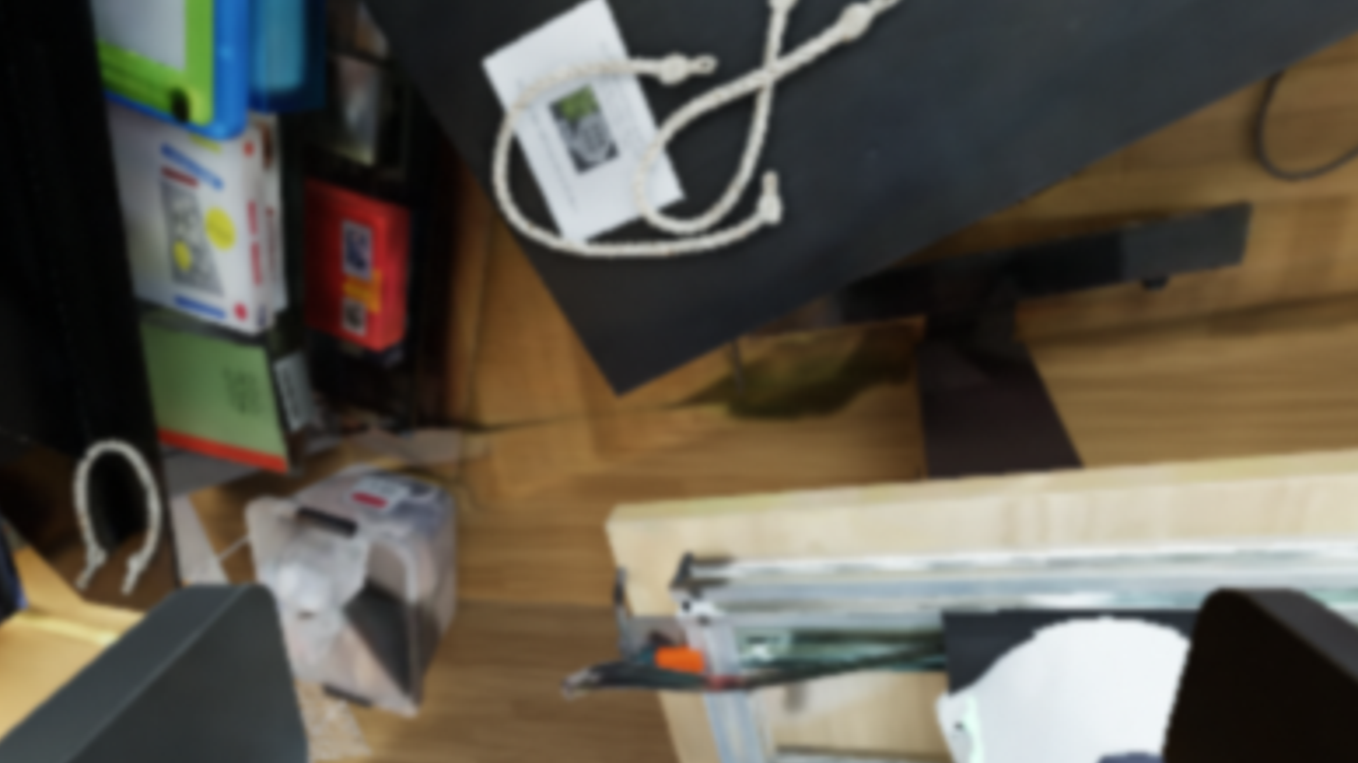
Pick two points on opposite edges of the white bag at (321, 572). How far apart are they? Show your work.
True size ≈ 16.0 cm
Opposite edges: (281, 563), (363, 582)
Apparent size = sqrt((363 - 281)^2 + (582 - 563)^2) = 84 px
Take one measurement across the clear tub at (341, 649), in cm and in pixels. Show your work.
True size ≈ 50.1 cm
Opposite edges: (350, 466), (350, 703)
Apparent size = 703 - 466 = 237 px
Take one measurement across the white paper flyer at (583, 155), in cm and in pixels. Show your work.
True size ≈ 12.4 cm
Opposite edges: (535, 175), (653, 128)
Apparent size = sqrt((653 - 535)^2 + (175 - 128)^2) = 127 px
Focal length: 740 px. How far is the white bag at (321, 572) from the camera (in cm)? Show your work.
Distance from the camera = focal length * true size / apparent size = 740 * 16.0 / 84 = 141.0 cm
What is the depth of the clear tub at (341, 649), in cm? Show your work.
Distance from the camera = focal length * true size / apparent size = 740 * 50.1 / 237 = 156.4 cm
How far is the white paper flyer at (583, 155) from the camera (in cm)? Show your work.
Distance from the camera = focal length * true size / apparent size = 740 * 12.4 / 127 = 72.3 cm
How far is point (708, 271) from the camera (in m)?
0.715
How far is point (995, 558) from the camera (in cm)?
46.2
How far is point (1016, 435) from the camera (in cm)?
79.7
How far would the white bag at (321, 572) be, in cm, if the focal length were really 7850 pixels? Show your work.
Distance from the camera = focal length * true size / apparent size = 7850 * 16.0 / 84 = 1495.2 cm
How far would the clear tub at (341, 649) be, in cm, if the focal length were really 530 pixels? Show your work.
Distance from the camera = focal length * true size / apparent size = 530 * 50.1 / 237 = 112.0 cm
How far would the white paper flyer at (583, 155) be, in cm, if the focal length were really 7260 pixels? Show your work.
Distance from the camera = focal length * true size / apparent size = 7260 * 12.4 / 127 = 708.9 cm
